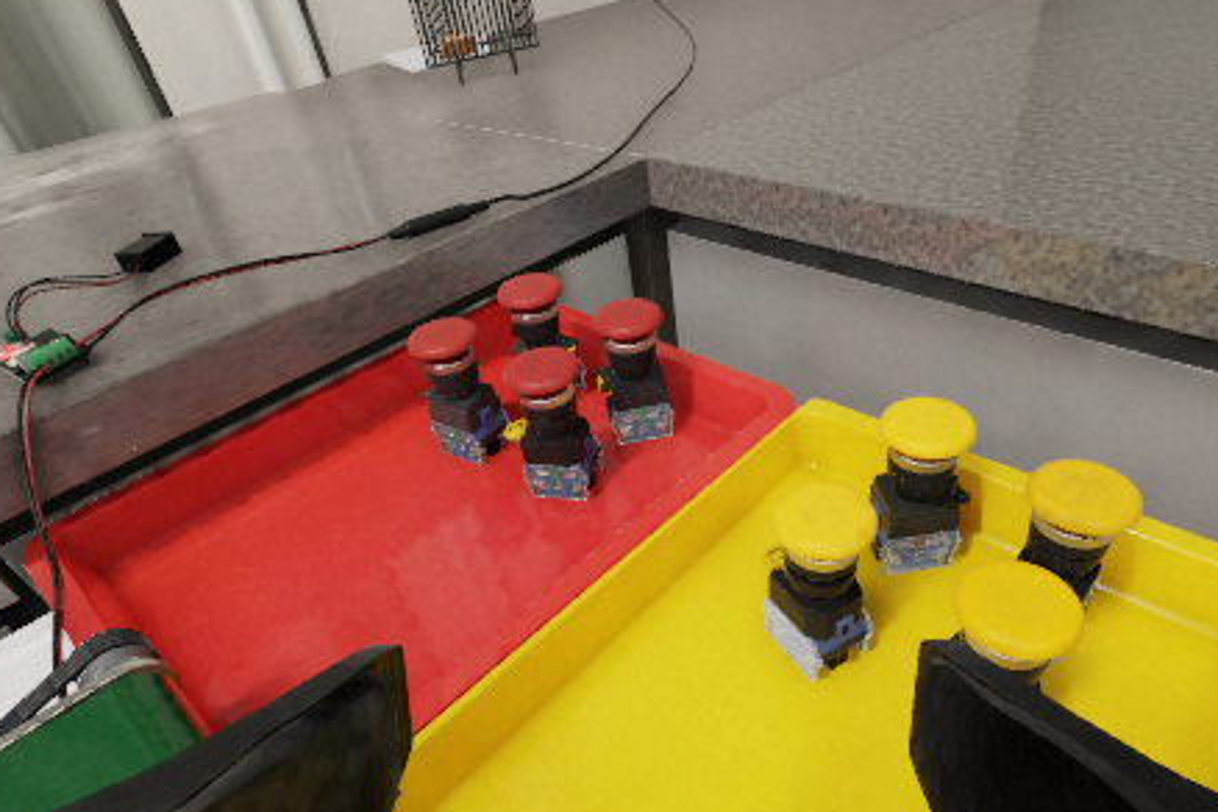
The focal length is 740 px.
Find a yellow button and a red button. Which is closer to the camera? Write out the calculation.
Yellow button: at (807, 635), depth ≈ 28.3 cm
Red button: at (635, 365), depth ≈ 39.2 cm
Depths: 28.3 < 39.2
Closer to the camera: yellow button
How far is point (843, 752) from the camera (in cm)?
27.0
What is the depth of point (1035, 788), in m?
0.072
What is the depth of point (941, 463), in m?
0.293
